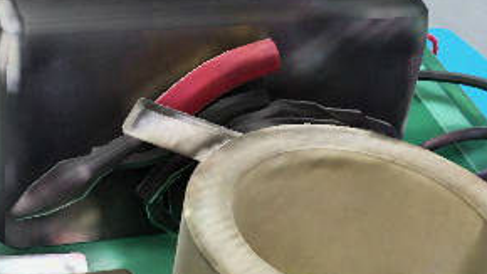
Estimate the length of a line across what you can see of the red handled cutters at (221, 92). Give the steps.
Real size ≈ 2.0 cm
Edge pixels: (210, 58), (231, 119)
Size in the image = √((231 - 210)² + (119 - 58)²) = 65 px
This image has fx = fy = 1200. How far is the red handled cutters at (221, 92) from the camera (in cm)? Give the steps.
Depth = focal length · real size / size in the image = 1200 · 2.0 / 65 = 36.9 cm
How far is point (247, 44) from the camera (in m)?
0.368
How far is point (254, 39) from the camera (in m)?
0.368
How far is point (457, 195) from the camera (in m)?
0.337
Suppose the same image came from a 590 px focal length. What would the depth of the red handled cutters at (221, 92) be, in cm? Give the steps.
Depth = focal length · real size / size in the image = 590 · 2.0 / 65 = 18.2 cm
